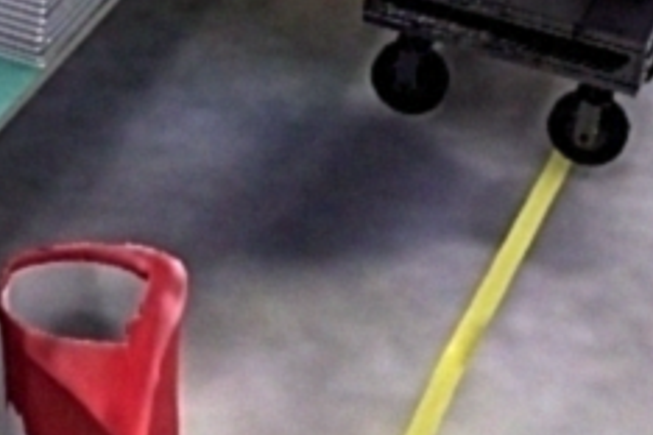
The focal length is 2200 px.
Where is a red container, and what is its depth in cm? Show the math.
Pixel: (59, 388)
Edge pixels: (3, 377), (177, 377)
Span in the image = 177 − 3 = 174 px
Actual span ≈ 29.5 cm
Depth = focal length × actual span / span in the image = 2200 × 29.5 / 174 = 373.0 cm
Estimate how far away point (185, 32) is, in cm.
507.2
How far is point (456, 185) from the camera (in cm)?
464.7
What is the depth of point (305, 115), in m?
4.822
